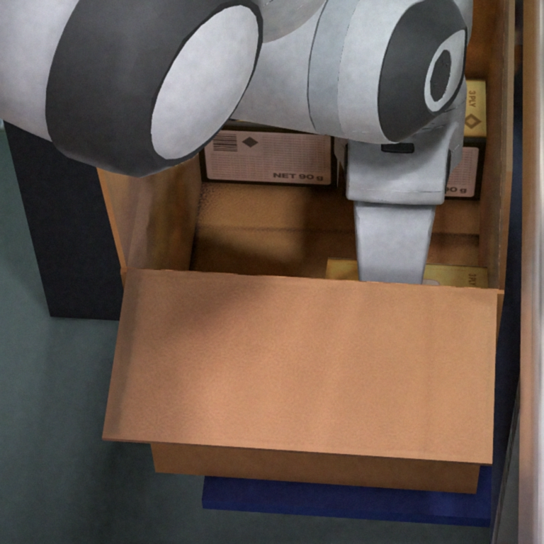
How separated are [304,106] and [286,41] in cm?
4.1

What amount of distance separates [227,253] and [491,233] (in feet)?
0.944

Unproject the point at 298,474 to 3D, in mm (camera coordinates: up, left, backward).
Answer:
(-153, -20, -1297)

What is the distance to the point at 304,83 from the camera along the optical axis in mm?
1028

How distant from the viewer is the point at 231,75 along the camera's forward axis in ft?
2.165

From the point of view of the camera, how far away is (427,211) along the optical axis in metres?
1.107

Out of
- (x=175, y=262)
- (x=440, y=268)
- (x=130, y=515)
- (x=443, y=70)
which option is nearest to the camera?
(x=443, y=70)

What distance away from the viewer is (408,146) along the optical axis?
111.1 cm

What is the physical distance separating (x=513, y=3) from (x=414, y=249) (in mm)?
168

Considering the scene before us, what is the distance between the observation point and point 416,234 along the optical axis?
110.3cm

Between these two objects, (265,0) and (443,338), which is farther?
(443,338)

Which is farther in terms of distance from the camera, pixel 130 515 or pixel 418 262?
pixel 130 515

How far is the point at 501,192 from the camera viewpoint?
1091 millimetres

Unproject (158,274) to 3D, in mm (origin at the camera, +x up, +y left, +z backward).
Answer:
(-2, 73, -1096)

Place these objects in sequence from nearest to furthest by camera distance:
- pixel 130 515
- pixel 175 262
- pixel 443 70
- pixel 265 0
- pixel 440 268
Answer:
pixel 265 0 → pixel 443 70 → pixel 440 268 → pixel 175 262 → pixel 130 515

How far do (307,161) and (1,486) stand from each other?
667mm

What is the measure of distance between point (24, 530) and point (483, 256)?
760mm

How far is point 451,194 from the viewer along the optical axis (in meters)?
1.441

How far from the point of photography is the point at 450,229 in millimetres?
1433

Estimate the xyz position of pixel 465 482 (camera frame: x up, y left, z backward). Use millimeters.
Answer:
(-157, -145, -1284)

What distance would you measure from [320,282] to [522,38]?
555mm

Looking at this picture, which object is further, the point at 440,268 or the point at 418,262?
the point at 440,268

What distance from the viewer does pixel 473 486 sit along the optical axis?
4.223ft
